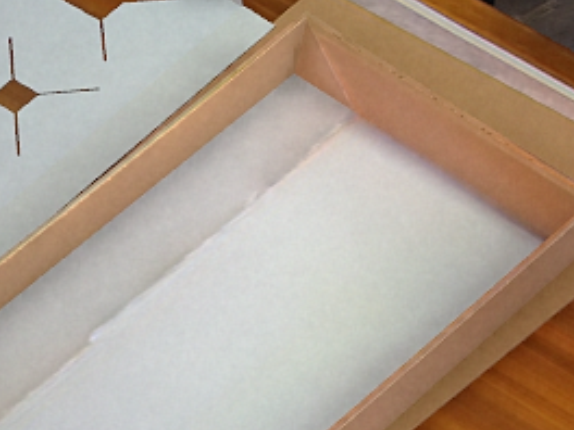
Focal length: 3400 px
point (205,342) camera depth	7.3 ft
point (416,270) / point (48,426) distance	0.9 ft
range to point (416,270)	7.5 ft
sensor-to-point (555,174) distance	7.4 ft
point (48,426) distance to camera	7.2 ft
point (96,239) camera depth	7.5 ft
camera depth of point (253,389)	7.2 ft
